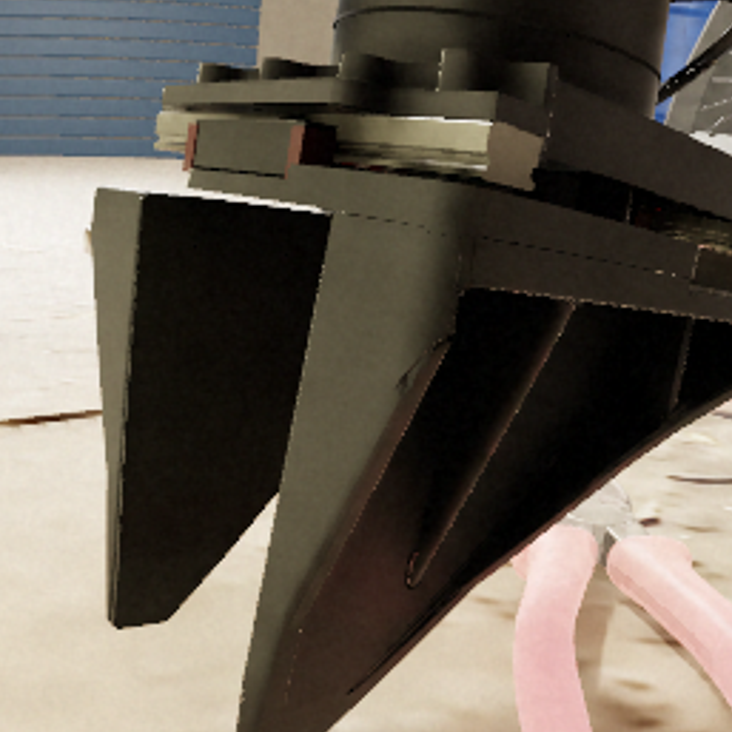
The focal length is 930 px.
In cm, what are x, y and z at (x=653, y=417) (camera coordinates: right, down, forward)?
(4.6, 0.7, 14.5)

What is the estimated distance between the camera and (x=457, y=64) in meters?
0.107

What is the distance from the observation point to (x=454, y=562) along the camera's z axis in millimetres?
138

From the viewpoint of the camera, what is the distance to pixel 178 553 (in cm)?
16.4

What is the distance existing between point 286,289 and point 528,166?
7.3 centimetres

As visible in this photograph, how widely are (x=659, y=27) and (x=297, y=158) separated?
2.67 inches

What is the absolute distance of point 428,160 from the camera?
10.8cm

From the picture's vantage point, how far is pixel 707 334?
0.542 ft

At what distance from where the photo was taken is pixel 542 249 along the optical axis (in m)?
0.105

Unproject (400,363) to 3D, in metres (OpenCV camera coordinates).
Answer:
(0.004, 0.000, 0.101)

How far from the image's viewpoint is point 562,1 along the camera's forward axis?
0.422 feet

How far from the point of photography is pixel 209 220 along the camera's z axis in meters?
0.156

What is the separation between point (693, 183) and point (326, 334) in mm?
68

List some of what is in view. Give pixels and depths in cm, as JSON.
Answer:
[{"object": "pink handled pliers", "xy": [542, 625], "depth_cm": 18.5}]
